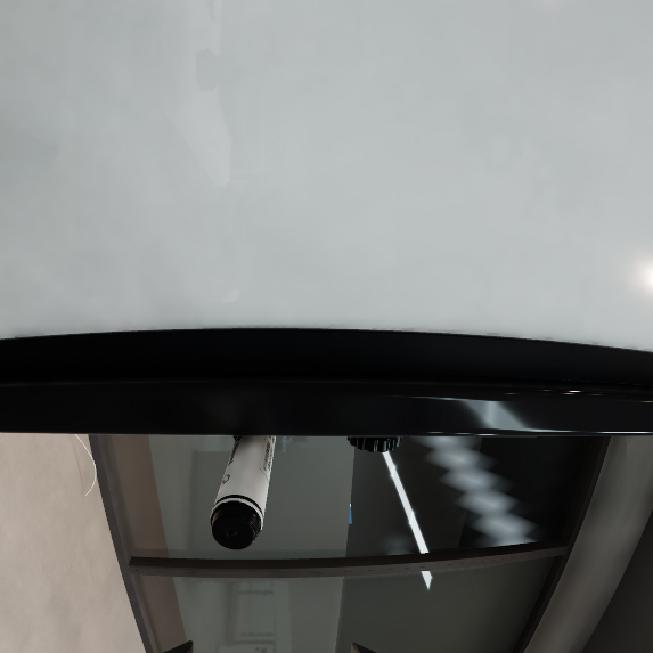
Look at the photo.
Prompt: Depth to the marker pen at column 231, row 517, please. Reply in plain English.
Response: Somewhere near 11.7 cm.

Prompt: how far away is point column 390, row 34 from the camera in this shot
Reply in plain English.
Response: Depth: 15.1 cm.

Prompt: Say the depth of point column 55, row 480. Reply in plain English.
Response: 143.4 cm, roughly.

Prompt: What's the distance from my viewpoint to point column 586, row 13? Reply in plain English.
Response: The depth is 15.2 cm.

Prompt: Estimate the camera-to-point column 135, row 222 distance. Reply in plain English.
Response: Roughly 15.7 cm from the viewpoint.

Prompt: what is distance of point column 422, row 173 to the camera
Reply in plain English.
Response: Maybe 16.3 cm.

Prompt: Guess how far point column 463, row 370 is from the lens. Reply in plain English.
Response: Close to 17.6 cm.

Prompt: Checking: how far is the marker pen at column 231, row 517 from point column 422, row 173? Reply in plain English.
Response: 13.3 cm

